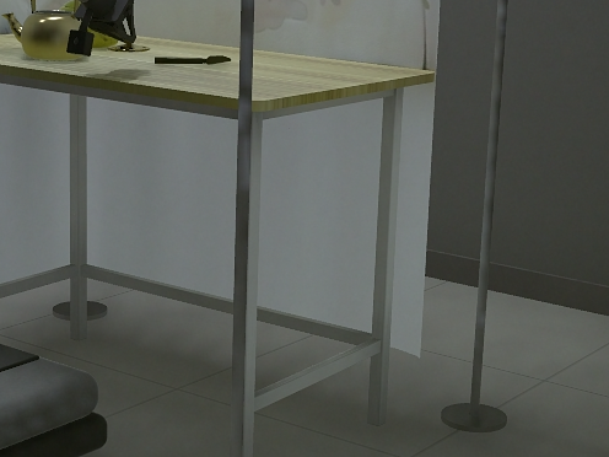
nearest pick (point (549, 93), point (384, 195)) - Point (384, 195)
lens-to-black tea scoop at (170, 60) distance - 2.66 metres
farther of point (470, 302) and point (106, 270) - Point (470, 302)
